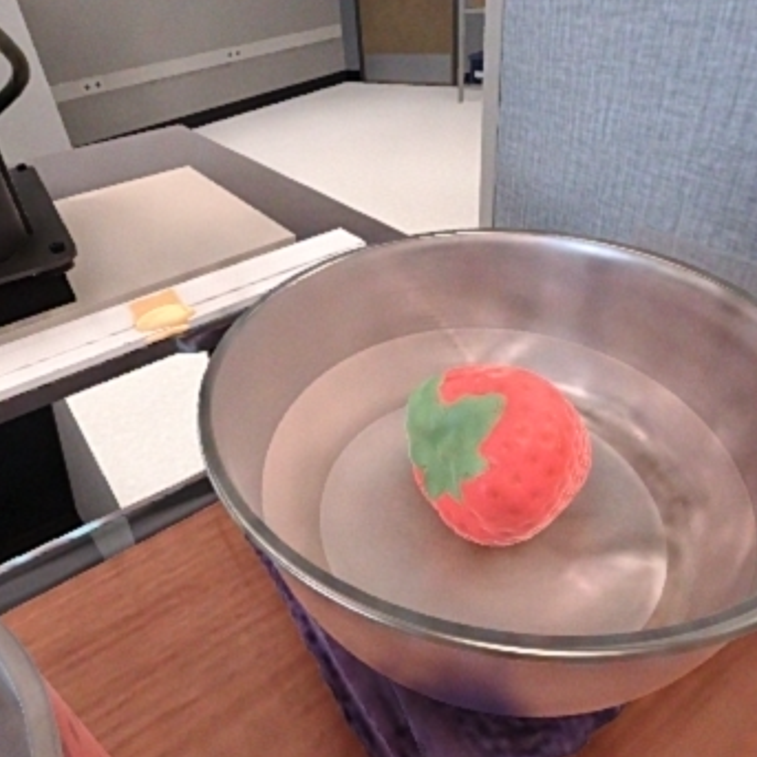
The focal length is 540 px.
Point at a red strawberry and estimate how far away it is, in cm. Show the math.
Position in the image: (464, 435)
Edge pixels: (445, 371), (548, 525)
Apparent size = √((548 - 445)² + (525 - 371)²) = 185 px
Actual size ≈ 3.8 cm
Distance = focal length · actual size / apparent size = 540 · 3.8 / 185 = 11.1 cm
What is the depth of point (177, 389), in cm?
139.5
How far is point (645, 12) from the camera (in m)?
0.300
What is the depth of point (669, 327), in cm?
13.3
